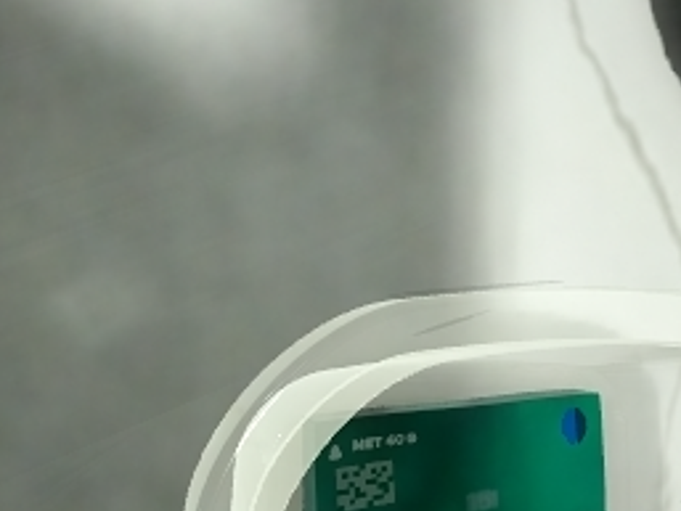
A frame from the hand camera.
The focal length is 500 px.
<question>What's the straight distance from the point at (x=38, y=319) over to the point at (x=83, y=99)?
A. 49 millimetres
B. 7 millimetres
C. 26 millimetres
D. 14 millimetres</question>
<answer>A</answer>
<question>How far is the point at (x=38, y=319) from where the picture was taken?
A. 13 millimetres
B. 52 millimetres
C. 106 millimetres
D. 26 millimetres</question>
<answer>C</answer>
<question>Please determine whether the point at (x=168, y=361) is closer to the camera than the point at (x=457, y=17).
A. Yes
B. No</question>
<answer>A</answer>
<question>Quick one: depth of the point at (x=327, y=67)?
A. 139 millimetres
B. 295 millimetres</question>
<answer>A</answer>
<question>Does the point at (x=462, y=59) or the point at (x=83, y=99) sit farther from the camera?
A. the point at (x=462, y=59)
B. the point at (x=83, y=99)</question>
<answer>A</answer>
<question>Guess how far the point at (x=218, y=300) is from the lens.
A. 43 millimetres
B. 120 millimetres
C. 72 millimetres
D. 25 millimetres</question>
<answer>B</answer>
